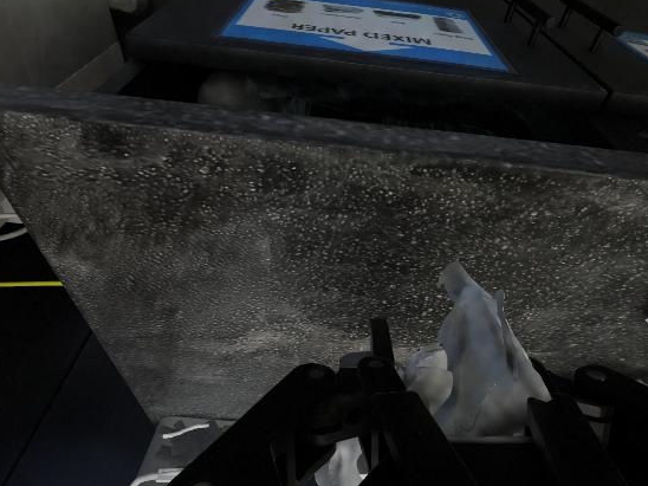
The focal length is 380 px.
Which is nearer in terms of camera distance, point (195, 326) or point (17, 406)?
point (195, 326)

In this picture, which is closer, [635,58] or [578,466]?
[578,466]

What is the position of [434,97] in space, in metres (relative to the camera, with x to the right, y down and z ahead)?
(0.120, -0.156, 0.408)

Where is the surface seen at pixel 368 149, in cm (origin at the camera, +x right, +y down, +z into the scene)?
(2.6, -5.3, 21.9)

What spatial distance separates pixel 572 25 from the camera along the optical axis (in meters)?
0.537

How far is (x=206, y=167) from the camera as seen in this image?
233 mm

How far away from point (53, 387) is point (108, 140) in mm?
719

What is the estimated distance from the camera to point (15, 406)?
2.323ft

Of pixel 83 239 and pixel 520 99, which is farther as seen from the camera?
pixel 520 99

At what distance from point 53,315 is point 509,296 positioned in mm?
921

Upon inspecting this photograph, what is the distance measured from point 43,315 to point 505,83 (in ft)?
3.169

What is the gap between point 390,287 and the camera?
0.985 ft

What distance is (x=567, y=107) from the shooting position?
14.60 inches

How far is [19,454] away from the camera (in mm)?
654

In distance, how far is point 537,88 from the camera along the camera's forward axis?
0.361 metres

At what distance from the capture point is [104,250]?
0.289 meters

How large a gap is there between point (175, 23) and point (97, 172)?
0.226 metres
